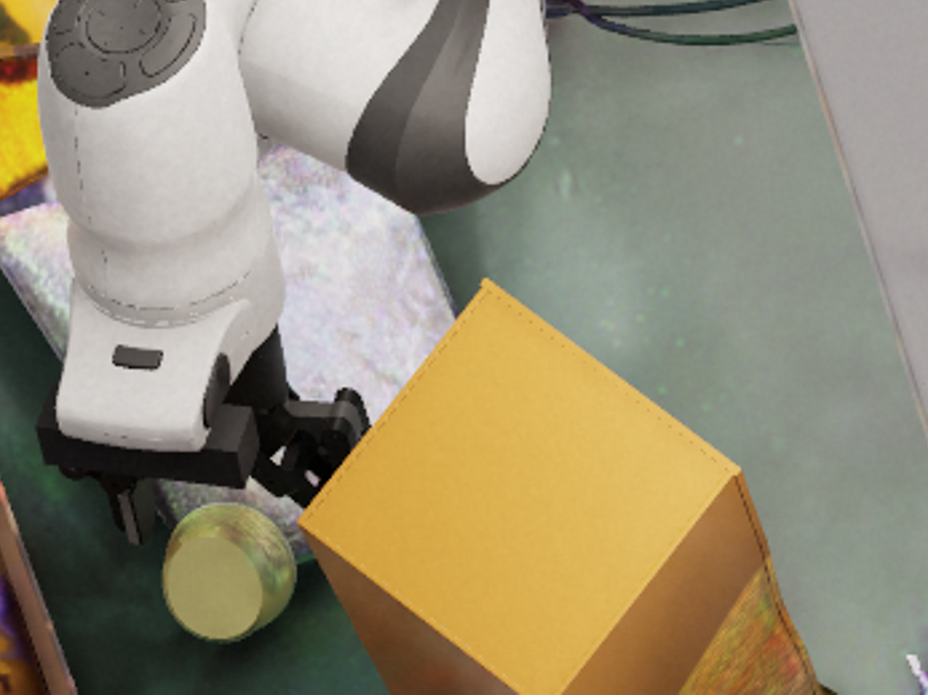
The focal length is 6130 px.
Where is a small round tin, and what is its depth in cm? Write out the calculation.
Pixel: (236, 549)
Opposite edges: (168, 608), (283, 532)
Size in pixels = sqrt((283 - 168)^2 + (608 - 532)^2) = 138 px
Actual size: about 6.4 cm
Depth = focal length * actual size / size in pixels = 6130 * 6.4 / 138 = 284.3 cm
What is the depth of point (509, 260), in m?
2.834
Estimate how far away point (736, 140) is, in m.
2.836
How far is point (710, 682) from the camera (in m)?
2.491
